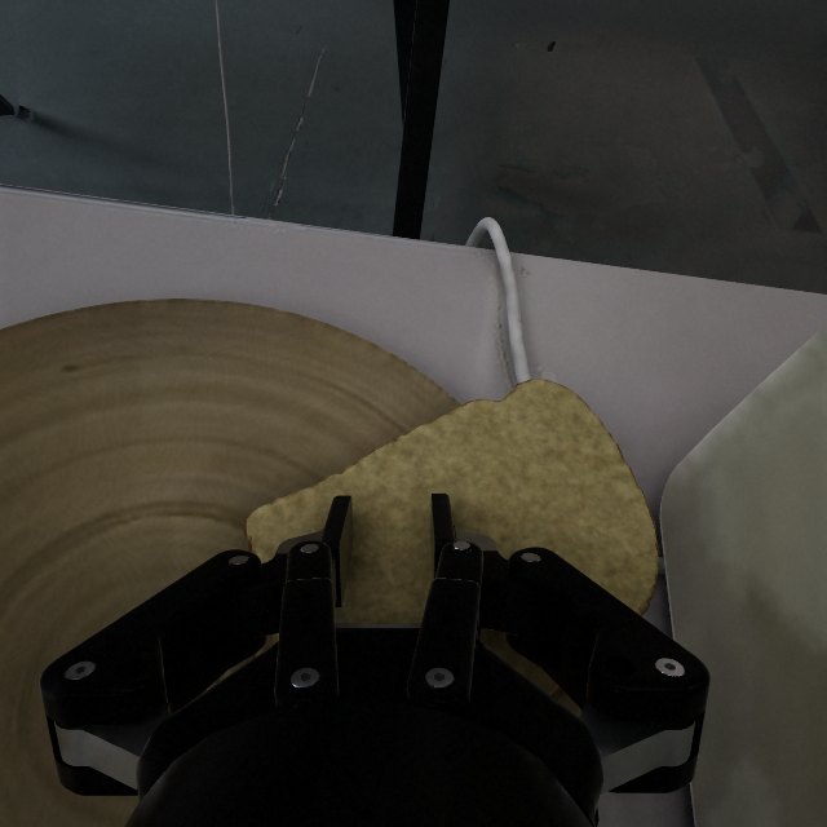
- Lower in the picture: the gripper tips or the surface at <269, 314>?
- the gripper tips
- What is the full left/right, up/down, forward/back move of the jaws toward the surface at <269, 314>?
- 0.058 m to the left, 0.063 m up and 0.080 m forward
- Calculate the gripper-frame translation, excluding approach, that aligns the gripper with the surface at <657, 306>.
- 0.147 m to the right and 0.058 m up
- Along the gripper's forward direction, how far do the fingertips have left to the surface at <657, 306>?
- ~0.153 m
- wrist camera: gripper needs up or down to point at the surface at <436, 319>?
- up
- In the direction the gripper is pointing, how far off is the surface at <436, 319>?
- ~0.124 m
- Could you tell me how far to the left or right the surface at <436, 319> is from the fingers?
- 0.020 m to the right
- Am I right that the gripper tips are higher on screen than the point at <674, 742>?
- yes
